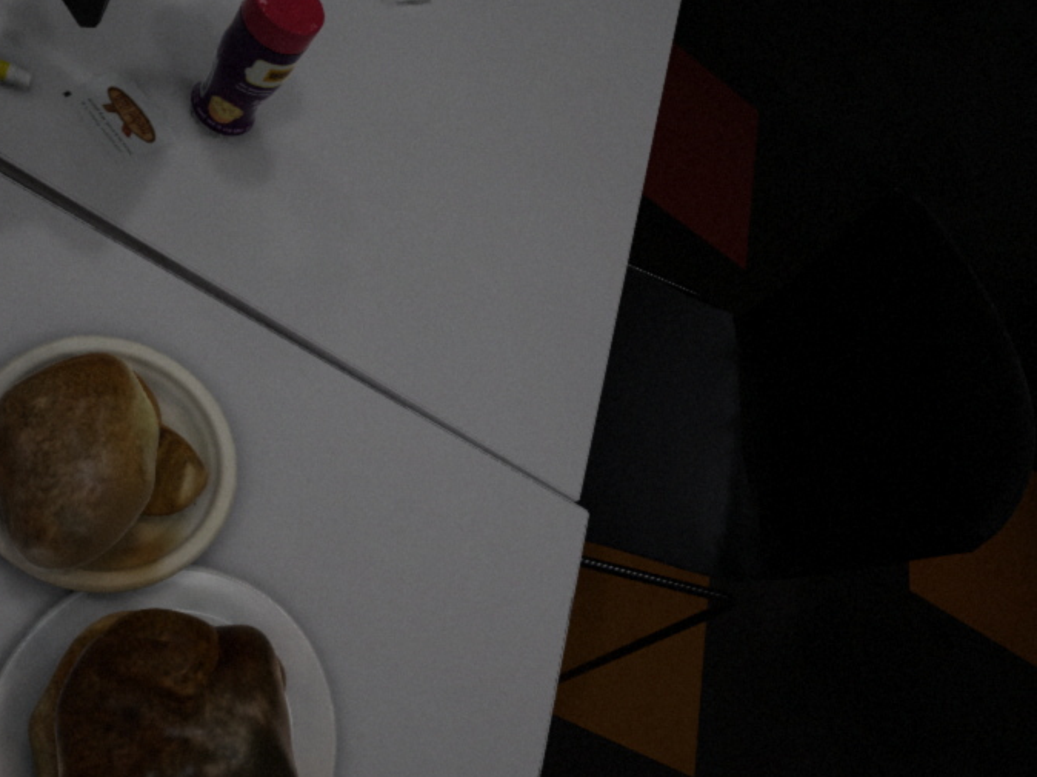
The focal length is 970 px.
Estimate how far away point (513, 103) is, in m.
0.891
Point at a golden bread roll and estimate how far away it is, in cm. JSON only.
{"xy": [46, 451], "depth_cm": 47.1}
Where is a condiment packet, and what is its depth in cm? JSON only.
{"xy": [102, 106], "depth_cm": 64.2}
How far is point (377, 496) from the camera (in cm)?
64.4
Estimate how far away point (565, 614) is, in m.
0.691
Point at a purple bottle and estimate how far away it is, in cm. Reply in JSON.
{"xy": [236, 83], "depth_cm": 64.2}
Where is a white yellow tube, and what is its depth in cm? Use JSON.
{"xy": [2, 66], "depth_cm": 60.2}
